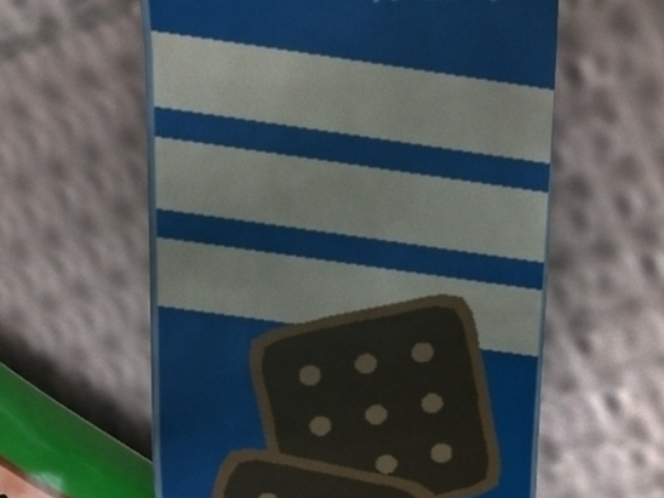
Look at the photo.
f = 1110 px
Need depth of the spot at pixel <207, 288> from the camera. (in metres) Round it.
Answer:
0.14 m
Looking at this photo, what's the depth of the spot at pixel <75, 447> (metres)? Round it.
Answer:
0.20 m
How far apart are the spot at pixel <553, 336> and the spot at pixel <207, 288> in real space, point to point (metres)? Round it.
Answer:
0.08 m
